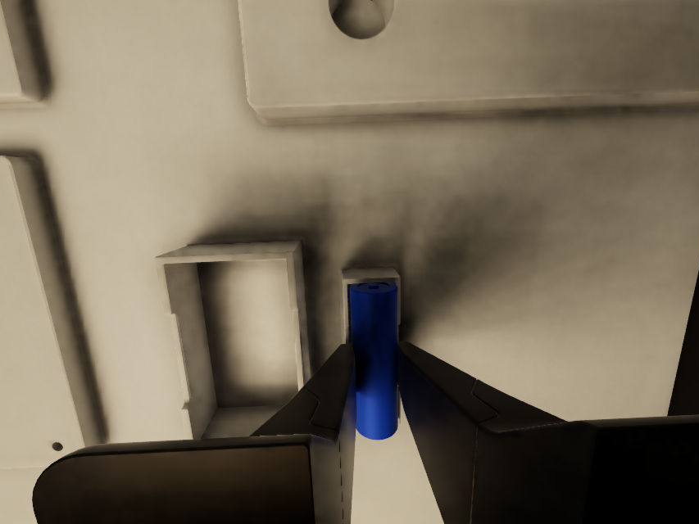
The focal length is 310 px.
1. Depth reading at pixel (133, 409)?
11.5 cm
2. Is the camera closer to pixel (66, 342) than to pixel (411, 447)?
Yes
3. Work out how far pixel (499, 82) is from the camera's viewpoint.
8.5 cm
